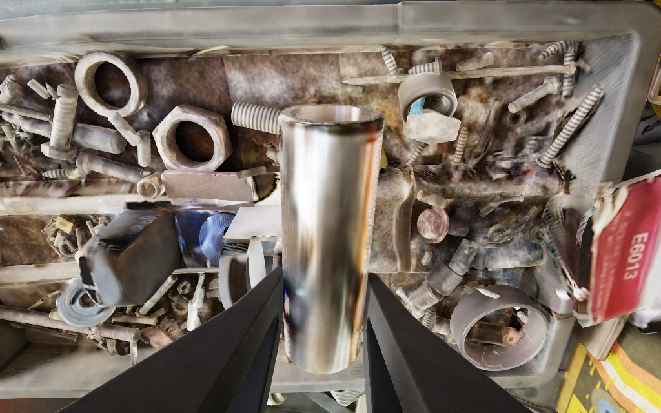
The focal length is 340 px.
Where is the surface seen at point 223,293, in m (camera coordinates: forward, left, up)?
(0.158, 0.049, -0.040)

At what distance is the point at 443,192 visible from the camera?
0.622 ft

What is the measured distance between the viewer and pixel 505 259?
21.0 centimetres

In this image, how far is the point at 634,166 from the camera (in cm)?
19.5

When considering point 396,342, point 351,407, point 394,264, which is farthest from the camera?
point 351,407

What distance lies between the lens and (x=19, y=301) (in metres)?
0.236

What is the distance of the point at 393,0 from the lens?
172 mm

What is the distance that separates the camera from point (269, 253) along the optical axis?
218 mm

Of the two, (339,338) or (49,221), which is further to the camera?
(49,221)

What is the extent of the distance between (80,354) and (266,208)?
0.194m

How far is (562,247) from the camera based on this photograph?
196mm

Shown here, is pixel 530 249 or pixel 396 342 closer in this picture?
pixel 396 342

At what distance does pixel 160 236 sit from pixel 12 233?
10.6cm

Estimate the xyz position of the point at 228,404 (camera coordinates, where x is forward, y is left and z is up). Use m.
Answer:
(0.061, 0.018, -0.035)

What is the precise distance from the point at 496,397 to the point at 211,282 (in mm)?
213

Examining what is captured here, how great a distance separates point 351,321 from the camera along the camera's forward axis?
0.349 feet

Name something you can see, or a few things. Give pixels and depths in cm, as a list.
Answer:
- small metal plate (213,181): 18.8 cm
- large hex nut (207,122): 17.7 cm
- shiny metal cylinder (332,168): 8.2 cm
- short socket (436,85): 16.3 cm
- grey metal disc (77,310): 22.3 cm
- metal ring (521,355): 22.6 cm

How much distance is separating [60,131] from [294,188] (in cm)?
16.3
